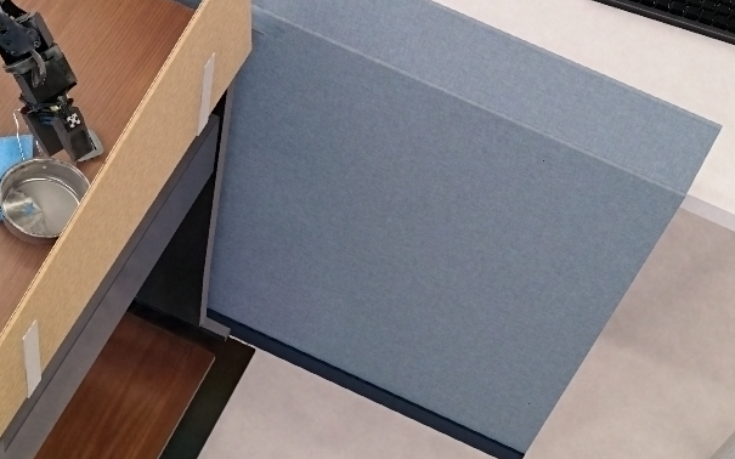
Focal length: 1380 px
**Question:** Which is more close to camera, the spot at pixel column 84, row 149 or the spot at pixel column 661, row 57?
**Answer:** The spot at pixel column 84, row 149

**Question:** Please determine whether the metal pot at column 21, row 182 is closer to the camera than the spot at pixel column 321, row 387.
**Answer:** Yes

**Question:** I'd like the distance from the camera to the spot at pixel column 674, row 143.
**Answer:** About 5.1 feet

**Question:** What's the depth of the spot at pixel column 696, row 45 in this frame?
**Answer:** About 5.7 feet

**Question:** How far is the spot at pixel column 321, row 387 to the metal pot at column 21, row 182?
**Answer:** About 2.8 feet

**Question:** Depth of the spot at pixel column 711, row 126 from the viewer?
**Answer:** About 5.1 feet

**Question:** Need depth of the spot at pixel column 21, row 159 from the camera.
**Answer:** About 4.9 feet

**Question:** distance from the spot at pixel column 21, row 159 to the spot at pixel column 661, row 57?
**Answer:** About 2.5 feet

